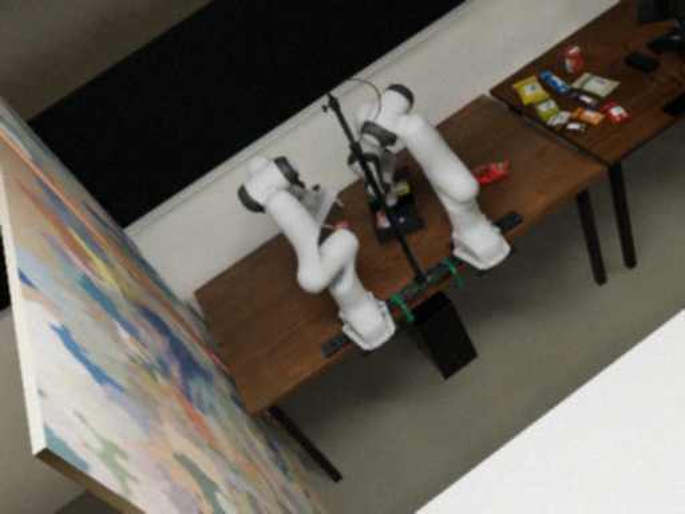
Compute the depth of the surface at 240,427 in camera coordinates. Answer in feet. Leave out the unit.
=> 8.0
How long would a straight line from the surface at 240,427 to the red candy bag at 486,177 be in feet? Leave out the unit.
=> 4.5
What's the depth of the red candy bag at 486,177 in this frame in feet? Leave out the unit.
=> 9.2
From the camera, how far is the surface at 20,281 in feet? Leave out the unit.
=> 4.6
